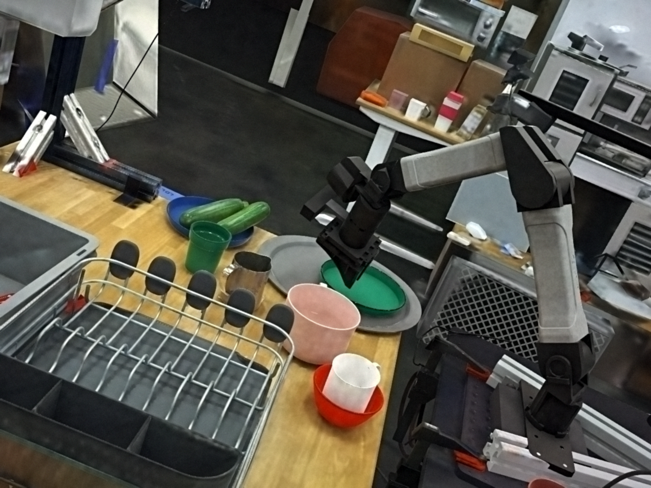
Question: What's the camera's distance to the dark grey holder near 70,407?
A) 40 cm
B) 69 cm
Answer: B)

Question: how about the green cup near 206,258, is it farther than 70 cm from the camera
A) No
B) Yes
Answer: B)

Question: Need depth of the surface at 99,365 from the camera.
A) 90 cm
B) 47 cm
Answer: A)

